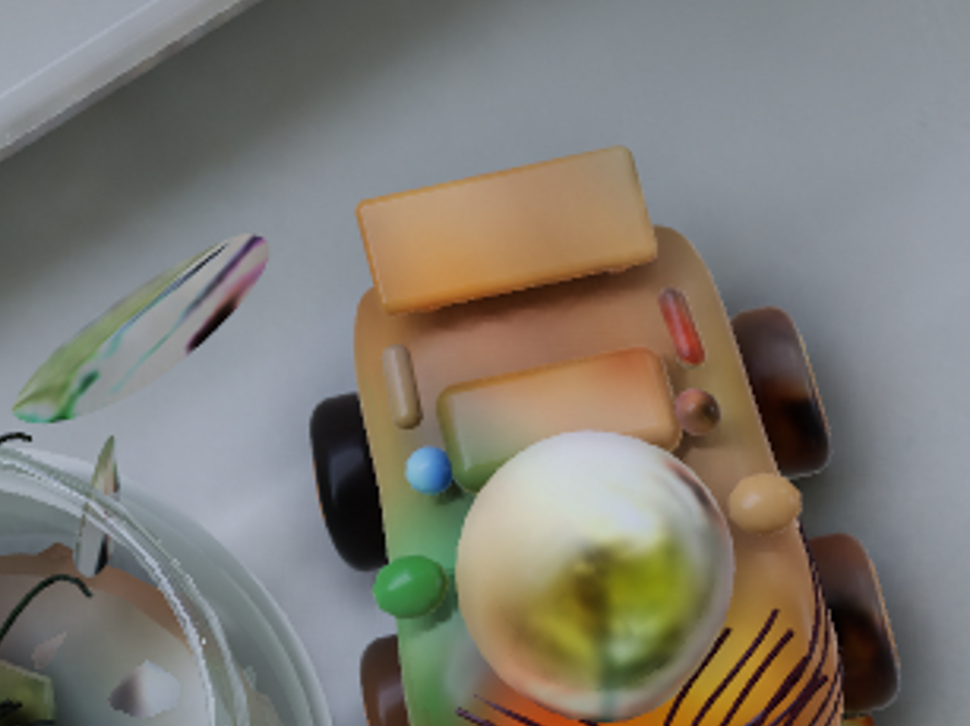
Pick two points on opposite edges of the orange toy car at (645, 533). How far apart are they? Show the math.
Actual size ≈ 6.8 cm
Edges: (372, 594), (798, 500)
Apparent size = √((798 − 372)² + (594 − 500)²) = 436 px
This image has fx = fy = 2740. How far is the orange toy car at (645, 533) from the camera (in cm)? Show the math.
Distance = focal length × actual size ÷ apparent size = 2740 × 6.8 ÷ 436 = 42.7 cm
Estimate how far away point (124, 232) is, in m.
0.506
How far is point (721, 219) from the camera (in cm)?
50.7
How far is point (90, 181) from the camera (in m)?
0.509
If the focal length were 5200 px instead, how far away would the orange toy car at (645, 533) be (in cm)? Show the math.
Distance = focal length × actual size ÷ apparent size = 5200 × 6.8 ÷ 436 = 81.1 cm
